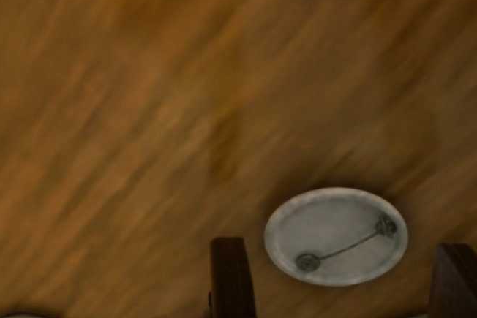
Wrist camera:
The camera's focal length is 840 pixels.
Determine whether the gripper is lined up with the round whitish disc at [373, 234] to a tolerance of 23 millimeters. Yep
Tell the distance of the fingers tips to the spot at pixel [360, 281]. approx 15 millimeters
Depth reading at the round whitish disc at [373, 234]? Depth: 169 millimeters.
